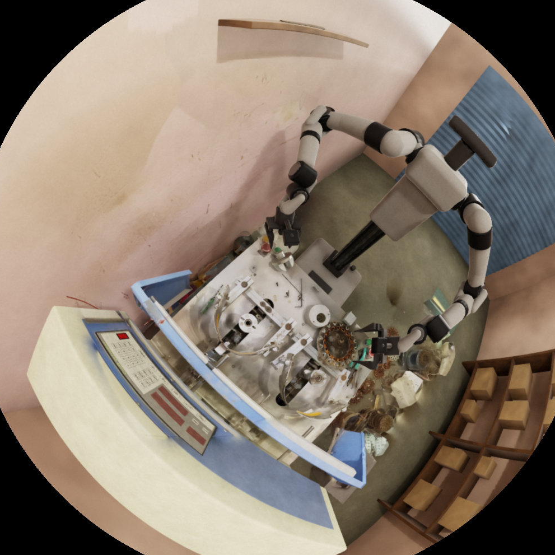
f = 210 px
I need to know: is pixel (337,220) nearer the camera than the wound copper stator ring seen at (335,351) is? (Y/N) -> N
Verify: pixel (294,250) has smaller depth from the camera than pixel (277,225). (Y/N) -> N
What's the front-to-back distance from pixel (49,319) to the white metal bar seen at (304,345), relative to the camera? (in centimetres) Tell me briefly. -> About 44.9 cm.
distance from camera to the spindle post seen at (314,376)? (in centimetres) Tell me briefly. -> I'd estimate 58.1 cm.
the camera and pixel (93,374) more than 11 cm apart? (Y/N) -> Y
